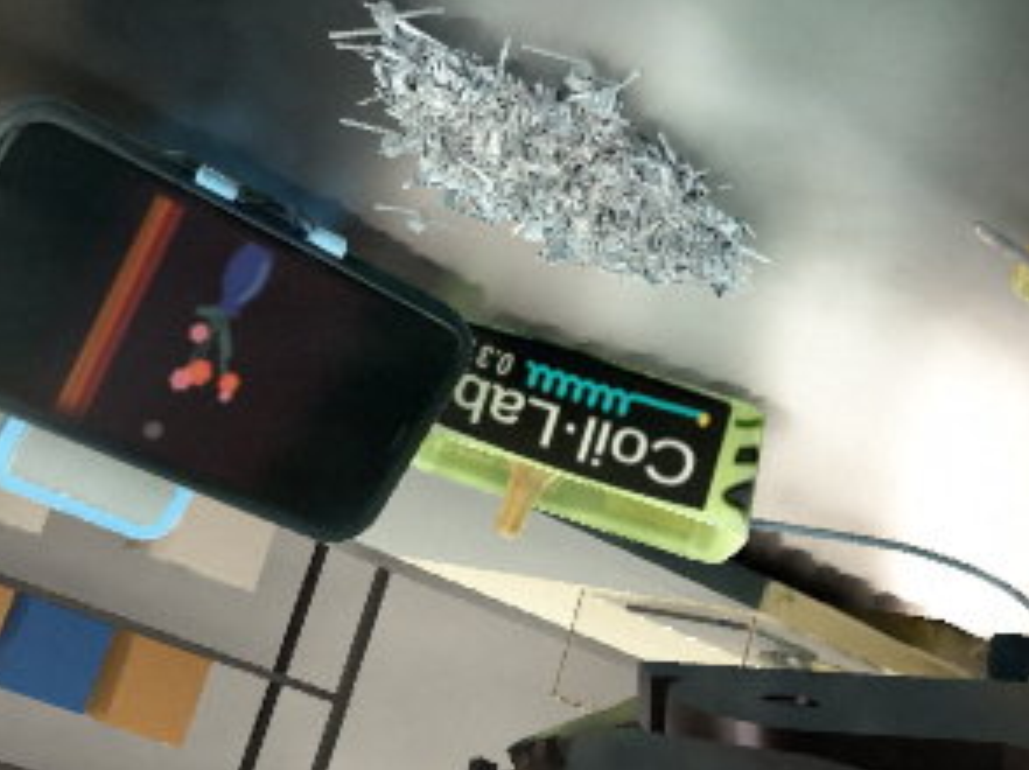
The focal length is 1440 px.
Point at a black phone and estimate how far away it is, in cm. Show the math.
Pixel: (355, 365)
Opposite edges: (36, 426), (171, 157)
Apparent size = sqrt((171 - 36)^2 + (426 - 157)^2) = 301 px
Physical size: about 7.7 cm
Distance from the camera = focal length * physical size / apparent size = 1440 * 7.7 / 301 = 36.8 cm
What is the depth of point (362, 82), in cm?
30.3
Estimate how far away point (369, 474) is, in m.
0.409
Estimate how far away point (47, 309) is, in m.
0.361
